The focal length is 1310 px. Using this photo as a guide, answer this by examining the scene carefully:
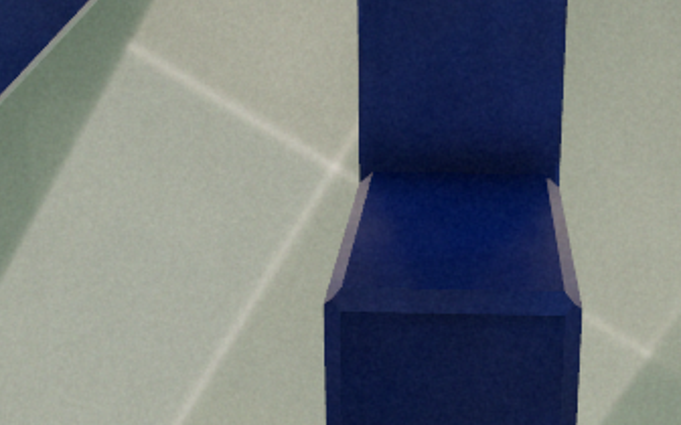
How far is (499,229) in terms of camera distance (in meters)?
0.079

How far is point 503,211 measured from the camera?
0.083 metres

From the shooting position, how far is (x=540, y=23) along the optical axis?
3.43 inches

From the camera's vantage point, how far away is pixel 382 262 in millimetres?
74

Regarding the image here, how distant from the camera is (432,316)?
7.0cm

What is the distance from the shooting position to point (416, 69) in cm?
8.9

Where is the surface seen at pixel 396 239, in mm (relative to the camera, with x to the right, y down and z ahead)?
(3, 2, 78)

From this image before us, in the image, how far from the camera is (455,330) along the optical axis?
0.070 metres

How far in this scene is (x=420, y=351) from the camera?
0.231ft

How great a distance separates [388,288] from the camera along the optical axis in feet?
0.231

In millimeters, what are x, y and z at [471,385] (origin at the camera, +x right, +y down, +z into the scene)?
(7, 9, 71)

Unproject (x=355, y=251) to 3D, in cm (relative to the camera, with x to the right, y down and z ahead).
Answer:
(0.1, 0.2, 7.6)
